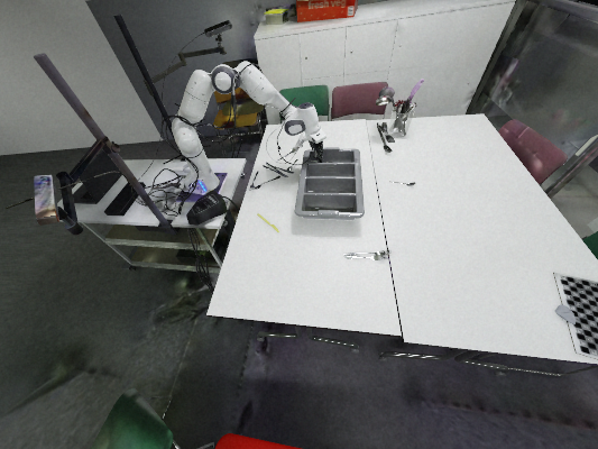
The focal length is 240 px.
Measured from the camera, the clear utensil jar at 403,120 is 154 cm away.
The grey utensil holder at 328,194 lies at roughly 120 cm from the camera.
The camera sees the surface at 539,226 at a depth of 114 cm.
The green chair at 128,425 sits 93 cm from the camera.
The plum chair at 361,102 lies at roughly 221 cm from the camera.
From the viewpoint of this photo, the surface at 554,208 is 120 cm away.
